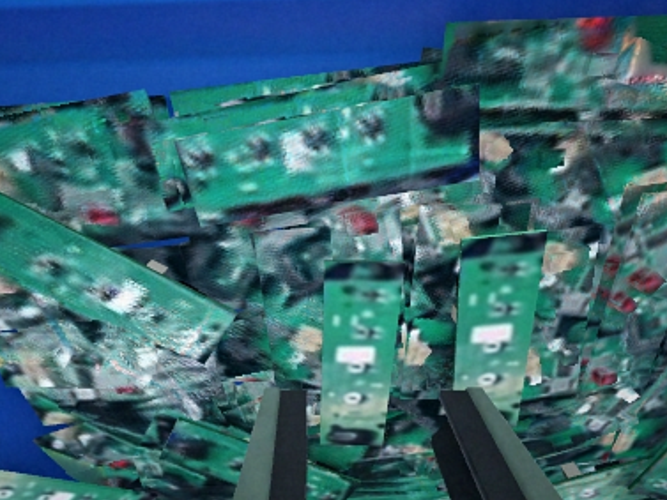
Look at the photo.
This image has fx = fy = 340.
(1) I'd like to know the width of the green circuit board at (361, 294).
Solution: 2.6 cm
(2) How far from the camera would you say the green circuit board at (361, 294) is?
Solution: 11.4 cm
